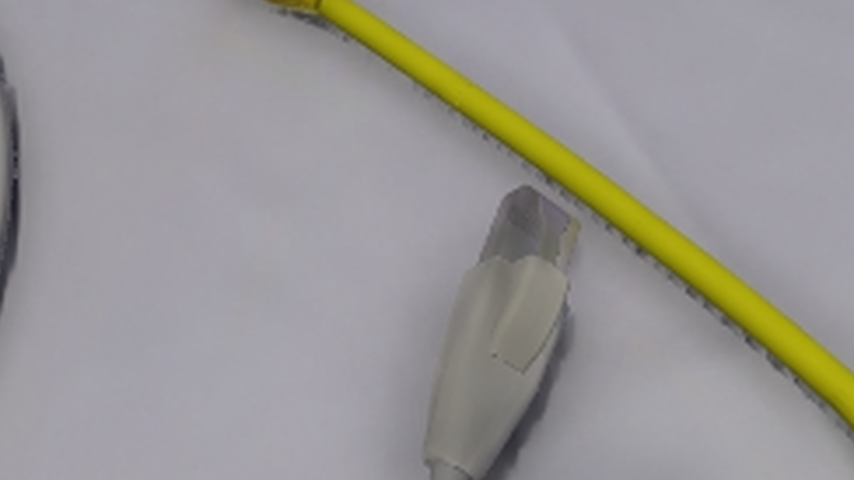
Let me know the depth of the light gray cable plug near (526,243).
a. 18.8 cm
b. 12.5 cm

b. 12.5 cm

Could a parallel gripper set to 3 cm close around the light gray cable plug near (526,243)?
a. Yes
b. No

a. Yes

